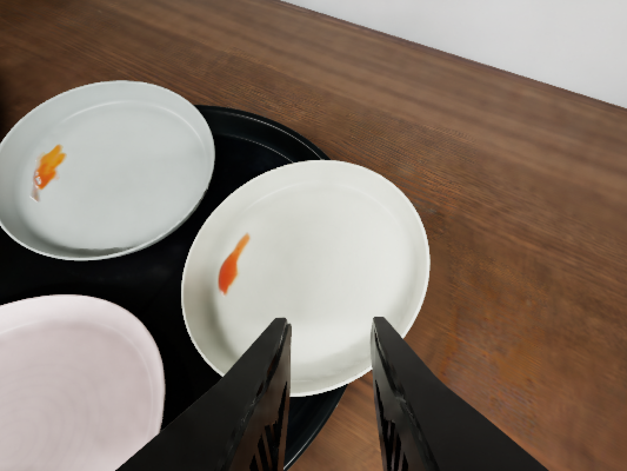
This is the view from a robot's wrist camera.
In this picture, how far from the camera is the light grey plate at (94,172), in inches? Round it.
It's about 12 inches away.

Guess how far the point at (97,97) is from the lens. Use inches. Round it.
13 inches or so.

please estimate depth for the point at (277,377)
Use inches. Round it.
3 inches.

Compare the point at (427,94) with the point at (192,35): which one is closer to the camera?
It looks like the point at (427,94) is nearer.

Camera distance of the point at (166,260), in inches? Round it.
Around 11 inches.

